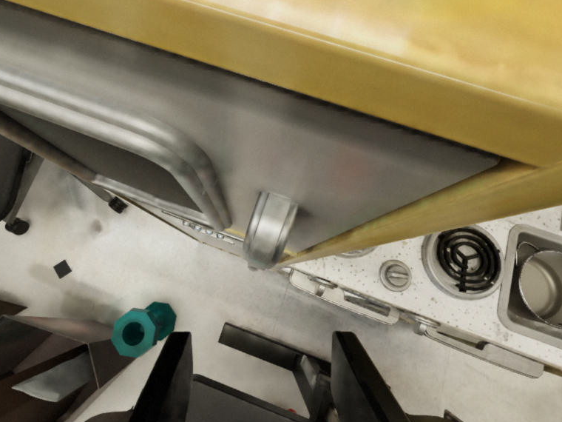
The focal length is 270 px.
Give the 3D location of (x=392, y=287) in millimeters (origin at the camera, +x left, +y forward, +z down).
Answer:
(-179, 473, 127)

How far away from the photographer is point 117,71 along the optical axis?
0.06 meters

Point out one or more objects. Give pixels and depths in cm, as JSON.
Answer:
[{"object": "teal spool-shaped stand", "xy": [125, 339], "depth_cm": 72.6}, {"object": "cooking pot", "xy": [557, 298], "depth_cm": 57.2}, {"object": "flat grey sheet", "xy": [43, 388], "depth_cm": 51.8}]

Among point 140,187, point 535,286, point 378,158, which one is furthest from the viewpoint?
point 535,286

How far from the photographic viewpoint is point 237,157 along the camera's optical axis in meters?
0.09

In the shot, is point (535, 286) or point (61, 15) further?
point (535, 286)

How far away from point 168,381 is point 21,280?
1.29 m

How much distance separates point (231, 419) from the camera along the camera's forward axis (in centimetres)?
28.6

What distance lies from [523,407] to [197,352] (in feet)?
3.70

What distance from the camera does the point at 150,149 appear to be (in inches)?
3.37

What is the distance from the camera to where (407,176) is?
7.0cm

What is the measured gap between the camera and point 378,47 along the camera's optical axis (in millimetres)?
39

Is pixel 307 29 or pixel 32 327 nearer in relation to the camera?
pixel 307 29

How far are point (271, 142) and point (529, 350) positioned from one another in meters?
0.62

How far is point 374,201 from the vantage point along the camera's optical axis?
90mm

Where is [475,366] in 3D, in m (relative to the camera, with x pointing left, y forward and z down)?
(-0.665, 1.032, 0.545)

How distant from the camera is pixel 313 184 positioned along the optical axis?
3.67 inches

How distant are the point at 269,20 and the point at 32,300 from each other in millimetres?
1306
